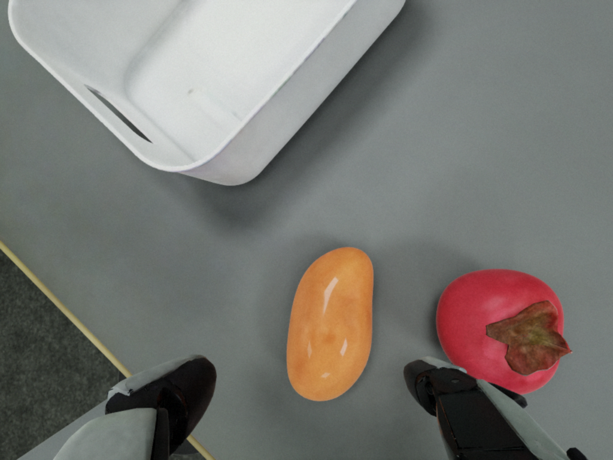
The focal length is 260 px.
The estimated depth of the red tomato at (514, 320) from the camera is sixteen centimetres.
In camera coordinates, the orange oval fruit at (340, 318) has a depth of eighteen centimetres.
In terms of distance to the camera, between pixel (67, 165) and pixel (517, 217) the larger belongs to pixel (67, 165).
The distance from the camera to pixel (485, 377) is sixteen centimetres.
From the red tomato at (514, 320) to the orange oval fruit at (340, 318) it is ten centimetres.
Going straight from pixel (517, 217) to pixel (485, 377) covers fourteen centimetres.
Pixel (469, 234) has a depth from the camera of twenty-three centimetres.
